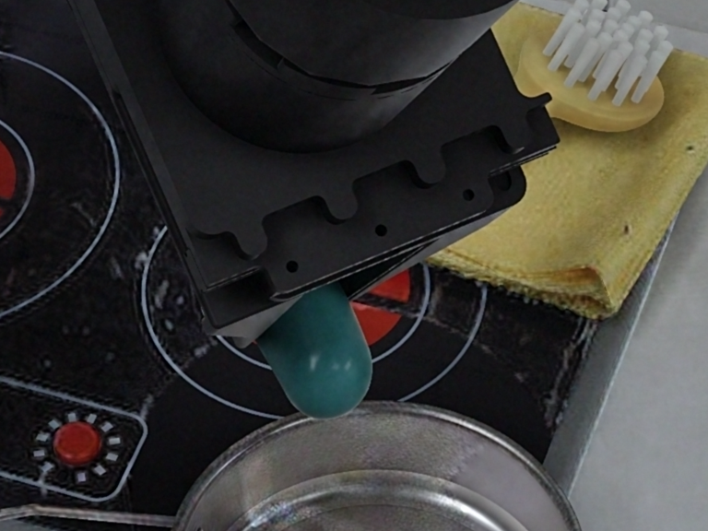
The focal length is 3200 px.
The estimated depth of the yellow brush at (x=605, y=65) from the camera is 85.4 centimeters.
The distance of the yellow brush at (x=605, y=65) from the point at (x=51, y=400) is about 17.2 centimeters.
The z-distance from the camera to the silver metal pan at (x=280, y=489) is 79.0 centimeters.
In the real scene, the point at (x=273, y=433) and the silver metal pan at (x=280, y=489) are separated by 2.1 centimeters, point to point.
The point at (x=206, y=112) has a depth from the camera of 63.0 centimeters.
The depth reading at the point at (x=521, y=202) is 85.8 centimeters.
